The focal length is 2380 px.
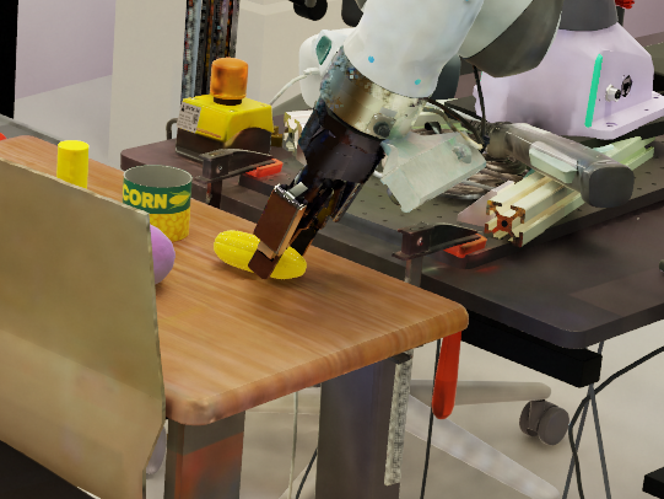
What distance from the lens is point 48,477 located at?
1965 millimetres

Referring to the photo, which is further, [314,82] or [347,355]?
[314,82]

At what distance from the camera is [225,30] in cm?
255.2

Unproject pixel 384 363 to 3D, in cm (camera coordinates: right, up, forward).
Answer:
(5.2, -11.2, 237.5)

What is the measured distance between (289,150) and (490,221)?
293mm

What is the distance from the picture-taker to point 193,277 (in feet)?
6.980

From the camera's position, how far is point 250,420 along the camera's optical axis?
3.682m

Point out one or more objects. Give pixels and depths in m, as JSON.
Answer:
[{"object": "clamp", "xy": [454, 235], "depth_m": 2.221}, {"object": "brown cardboard sheet", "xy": [55, 347], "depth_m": 1.939}]

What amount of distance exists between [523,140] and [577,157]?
0.268 feet

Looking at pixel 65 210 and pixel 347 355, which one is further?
pixel 347 355

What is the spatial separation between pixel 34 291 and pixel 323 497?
2.038 feet

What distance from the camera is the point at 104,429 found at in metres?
1.931

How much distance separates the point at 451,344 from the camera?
89.09 inches

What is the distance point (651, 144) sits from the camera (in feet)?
8.460

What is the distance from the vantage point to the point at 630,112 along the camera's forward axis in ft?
8.202

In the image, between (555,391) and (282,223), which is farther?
(555,391)

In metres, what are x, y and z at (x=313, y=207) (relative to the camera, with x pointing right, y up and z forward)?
(-0.016, 0.037, 2.077)

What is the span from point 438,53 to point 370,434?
1.779 ft
